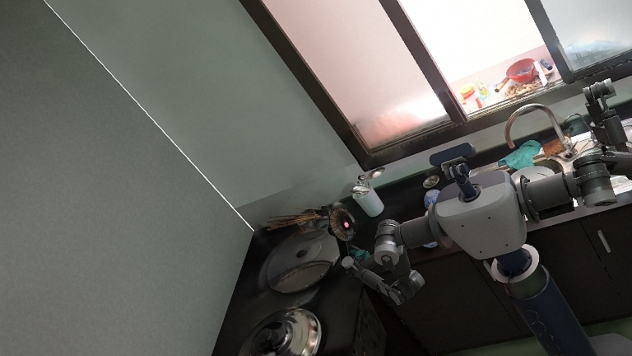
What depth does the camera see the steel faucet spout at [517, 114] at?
2.81 metres.
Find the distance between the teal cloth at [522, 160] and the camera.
3.10 metres.
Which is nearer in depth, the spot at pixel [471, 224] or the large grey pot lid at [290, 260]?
The spot at pixel [471, 224].
